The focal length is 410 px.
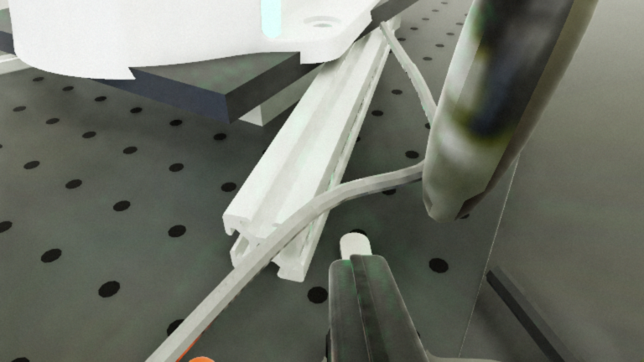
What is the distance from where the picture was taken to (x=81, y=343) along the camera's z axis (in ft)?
0.322

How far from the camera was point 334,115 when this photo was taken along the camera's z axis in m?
0.144

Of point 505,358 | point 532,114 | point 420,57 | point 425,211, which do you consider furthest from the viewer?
point 420,57

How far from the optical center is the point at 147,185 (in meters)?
0.147

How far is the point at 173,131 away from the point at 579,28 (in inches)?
6.06

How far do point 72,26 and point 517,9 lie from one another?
0.150m

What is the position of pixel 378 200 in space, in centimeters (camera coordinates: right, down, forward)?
(1.9, 0.7, 13.9)

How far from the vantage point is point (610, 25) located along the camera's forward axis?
12.57 inches

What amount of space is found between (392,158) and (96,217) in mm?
106

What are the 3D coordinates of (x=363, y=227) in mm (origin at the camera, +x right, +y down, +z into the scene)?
(13, 15, 129)

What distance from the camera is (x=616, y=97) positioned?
22.1 centimetres

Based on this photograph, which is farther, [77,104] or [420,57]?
[420,57]

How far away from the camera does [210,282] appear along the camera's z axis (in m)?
0.112

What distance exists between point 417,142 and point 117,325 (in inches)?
4.86

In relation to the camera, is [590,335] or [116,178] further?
[116,178]

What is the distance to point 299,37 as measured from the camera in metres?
0.161

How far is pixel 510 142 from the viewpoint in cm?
7.0
